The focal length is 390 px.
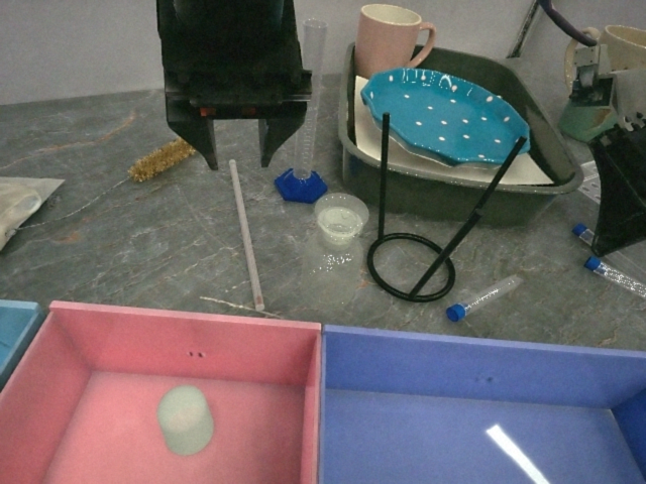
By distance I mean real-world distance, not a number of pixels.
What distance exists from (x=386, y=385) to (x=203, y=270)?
0.580 feet

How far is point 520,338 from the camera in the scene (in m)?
0.327

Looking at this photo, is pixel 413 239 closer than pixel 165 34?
No

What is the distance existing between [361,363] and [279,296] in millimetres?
105

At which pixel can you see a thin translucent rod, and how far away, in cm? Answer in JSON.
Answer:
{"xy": [254, 273], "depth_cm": 33.2}

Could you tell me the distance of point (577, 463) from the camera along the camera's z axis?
25.9 centimetres

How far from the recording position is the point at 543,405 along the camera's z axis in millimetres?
285

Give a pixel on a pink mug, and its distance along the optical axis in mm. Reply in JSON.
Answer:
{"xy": [382, 26], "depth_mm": 506}

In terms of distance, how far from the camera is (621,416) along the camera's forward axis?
279 millimetres

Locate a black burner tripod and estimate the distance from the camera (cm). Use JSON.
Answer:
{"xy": [450, 247], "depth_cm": 26.2}

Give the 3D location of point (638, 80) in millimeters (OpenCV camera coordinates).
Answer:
(285, -146, 355)

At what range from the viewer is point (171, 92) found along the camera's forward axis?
0.690ft

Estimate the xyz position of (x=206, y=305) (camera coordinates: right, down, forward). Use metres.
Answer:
(-0.093, 0.050, 0.314)

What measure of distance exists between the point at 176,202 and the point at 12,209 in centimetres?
13.3

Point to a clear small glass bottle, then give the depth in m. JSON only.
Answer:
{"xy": [335, 271], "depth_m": 0.286}

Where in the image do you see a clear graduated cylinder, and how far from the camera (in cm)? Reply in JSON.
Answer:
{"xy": [302, 176], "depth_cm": 41.1}

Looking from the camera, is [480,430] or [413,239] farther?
[413,239]

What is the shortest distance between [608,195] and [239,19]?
373 mm

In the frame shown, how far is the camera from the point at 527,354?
234 millimetres

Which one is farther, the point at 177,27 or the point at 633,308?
the point at 633,308

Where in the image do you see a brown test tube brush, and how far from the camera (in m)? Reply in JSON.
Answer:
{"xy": [148, 161], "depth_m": 0.409}

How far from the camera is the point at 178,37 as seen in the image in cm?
21.0

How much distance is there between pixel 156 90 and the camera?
1.794ft
